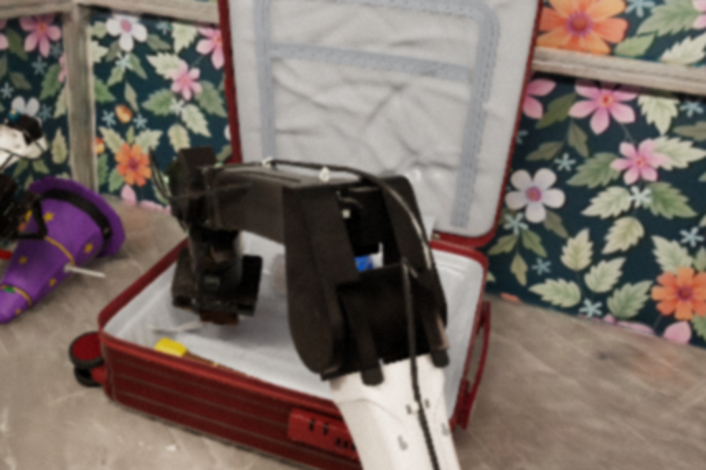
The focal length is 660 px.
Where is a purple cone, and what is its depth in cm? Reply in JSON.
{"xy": [84, 208], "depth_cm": 100.5}
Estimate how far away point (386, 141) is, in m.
0.968
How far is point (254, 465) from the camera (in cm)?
72.5
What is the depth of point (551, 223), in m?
1.045
